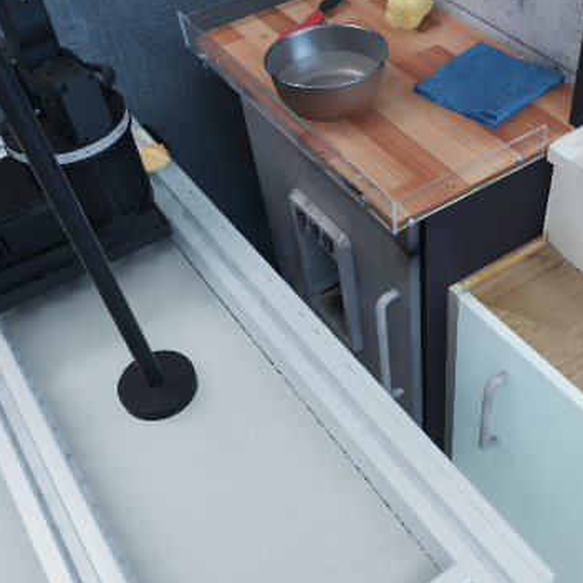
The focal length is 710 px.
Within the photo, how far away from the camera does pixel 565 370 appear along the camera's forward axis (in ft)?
1.979

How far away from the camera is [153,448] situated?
52.6 centimetres

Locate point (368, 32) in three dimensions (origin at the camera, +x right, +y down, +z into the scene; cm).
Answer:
(7.8, -25.2, 71.4)

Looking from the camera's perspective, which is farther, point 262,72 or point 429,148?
point 262,72

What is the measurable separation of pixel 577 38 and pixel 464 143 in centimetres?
14.5

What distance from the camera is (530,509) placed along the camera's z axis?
2.489 ft

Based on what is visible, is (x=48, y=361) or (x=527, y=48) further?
(x=527, y=48)

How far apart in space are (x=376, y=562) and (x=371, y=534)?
1.9cm

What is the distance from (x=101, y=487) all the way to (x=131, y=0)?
1.929 feet

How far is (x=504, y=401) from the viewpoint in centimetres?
69.5

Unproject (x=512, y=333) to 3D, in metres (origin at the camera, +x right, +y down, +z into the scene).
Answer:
(0.206, 0.040, 0.639)

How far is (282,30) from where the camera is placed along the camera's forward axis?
32.89 inches

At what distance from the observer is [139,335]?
0.511 m

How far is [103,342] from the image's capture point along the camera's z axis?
60.6cm

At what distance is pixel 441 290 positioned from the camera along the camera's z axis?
0.688 metres

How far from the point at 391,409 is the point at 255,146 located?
510 mm

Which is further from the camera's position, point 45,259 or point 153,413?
point 45,259

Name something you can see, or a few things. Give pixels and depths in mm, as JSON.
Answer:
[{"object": "blue folded cloth", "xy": [477, 78], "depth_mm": 705}, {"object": "yellow capsicum", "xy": [399, 15], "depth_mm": 788}, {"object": "silver metal bowl", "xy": [305, 67], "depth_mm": 750}]
